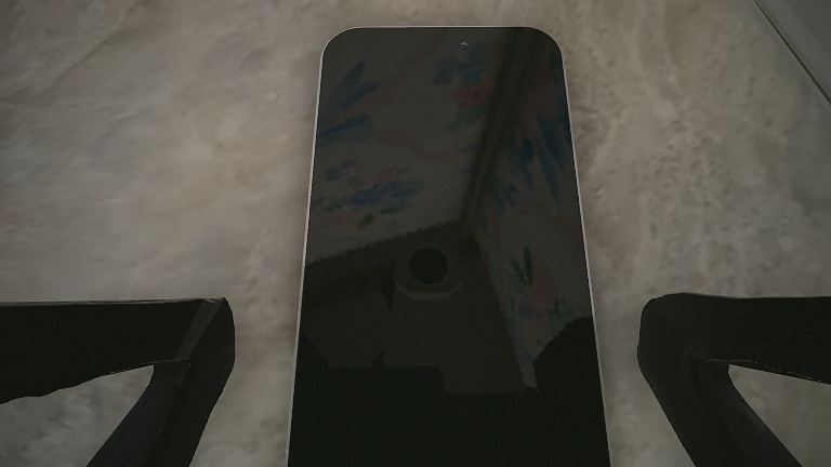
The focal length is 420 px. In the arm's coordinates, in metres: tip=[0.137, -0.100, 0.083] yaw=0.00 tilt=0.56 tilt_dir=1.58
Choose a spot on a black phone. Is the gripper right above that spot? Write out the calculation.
Black phone: pixel (478, 371)
Going straight down, the gripper lands at: (432, 338)
Error right in the picture ≈ 0.010 m
Error up in the picture ≈ -0.007 m
Picture right, in the arm's axes = (cos(yaw), sin(yaw)) = (cos(0.00), sin(0.00)) = (1.000, 0.000)
Picture up, in the arm's axes = (-sin(yaw), cos(yaw)) = (0.000, 1.000)
Move = error right × picture right + error up × picture up = 0.010 × (1.000, 0.000) + (-0.007) × (0.000, 1.000) = (0.010, -0.007) m
Goal = tip + move = (0.137, -0.100) + (0.010, -0.007) = (0.147, -0.107) m
Distance to move = √(0.010² + (-0.007)²) = 0.012 m
Lined up (within 0.02 m)? 0.012 < 0.02, so yes
